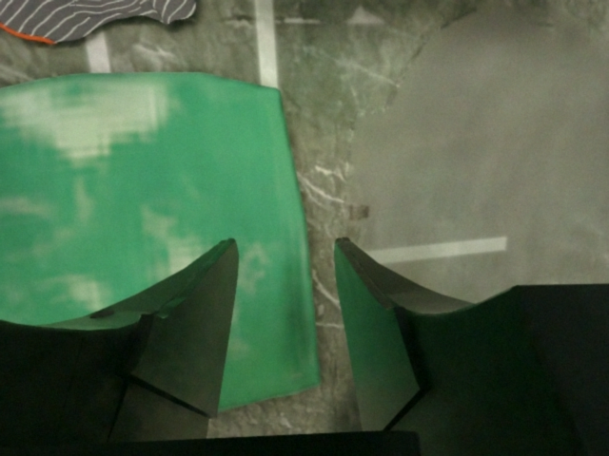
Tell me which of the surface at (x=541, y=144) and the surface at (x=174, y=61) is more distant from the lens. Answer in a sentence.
Seen from the camera, of the surface at (x=541, y=144) and the surface at (x=174, y=61) the further one is the surface at (x=541, y=144).
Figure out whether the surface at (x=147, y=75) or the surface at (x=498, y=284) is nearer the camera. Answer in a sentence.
From the camera's viewpoint, the closer of the surface at (x=498, y=284) and the surface at (x=147, y=75) is the surface at (x=147, y=75).
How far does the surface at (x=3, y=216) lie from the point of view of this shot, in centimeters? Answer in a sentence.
The distance from the camera to the surface at (x=3, y=216) is 20.4 cm.
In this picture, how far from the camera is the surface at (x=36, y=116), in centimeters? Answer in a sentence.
From the lens, the surface at (x=36, y=116) is about 19.4 cm away.
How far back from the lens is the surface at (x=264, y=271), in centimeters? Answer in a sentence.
The distance from the camera to the surface at (x=264, y=271) is 24.1 cm.
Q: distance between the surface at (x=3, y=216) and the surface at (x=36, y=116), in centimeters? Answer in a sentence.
A straight line from the surface at (x=3, y=216) to the surface at (x=36, y=116) would be 6.4 cm long.
